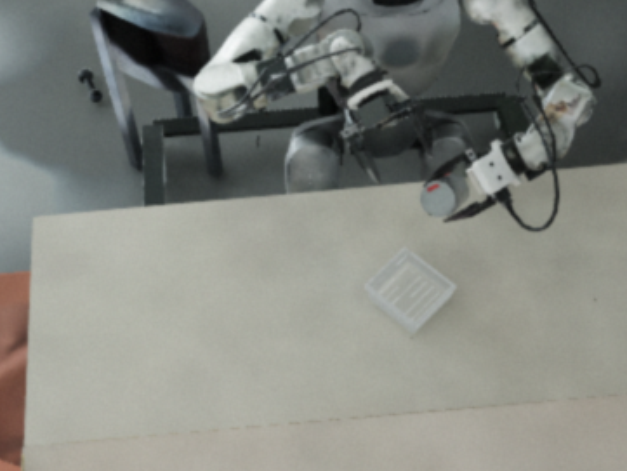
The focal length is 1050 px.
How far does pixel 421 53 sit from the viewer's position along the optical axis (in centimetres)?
155.4

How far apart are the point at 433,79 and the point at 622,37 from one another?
4.584 feet

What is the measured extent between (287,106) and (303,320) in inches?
50.89

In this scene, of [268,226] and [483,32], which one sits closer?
[268,226]

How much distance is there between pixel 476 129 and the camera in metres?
2.727

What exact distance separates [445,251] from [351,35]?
400 mm

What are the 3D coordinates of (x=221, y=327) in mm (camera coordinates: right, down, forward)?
(-138, 138, 1567)

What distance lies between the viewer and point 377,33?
4.967 ft

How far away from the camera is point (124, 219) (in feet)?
5.480

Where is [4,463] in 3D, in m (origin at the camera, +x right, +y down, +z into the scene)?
(-0.667, 0.492, 2.232)

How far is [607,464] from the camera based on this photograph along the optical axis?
1.449 metres

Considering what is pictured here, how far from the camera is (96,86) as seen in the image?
9.266 feet

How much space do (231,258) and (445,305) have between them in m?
0.335

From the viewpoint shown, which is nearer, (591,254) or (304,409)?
(304,409)

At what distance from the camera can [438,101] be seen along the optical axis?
8.624 feet

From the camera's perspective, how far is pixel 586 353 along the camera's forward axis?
5.046 ft

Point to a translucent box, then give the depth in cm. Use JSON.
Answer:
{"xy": [410, 280], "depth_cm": 160.3}

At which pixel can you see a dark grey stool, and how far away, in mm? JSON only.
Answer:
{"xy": [167, 21], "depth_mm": 2169}

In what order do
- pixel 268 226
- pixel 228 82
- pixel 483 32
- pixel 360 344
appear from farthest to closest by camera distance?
1. pixel 483 32
2. pixel 268 226
3. pixel 360 344
4. pixel 228 82
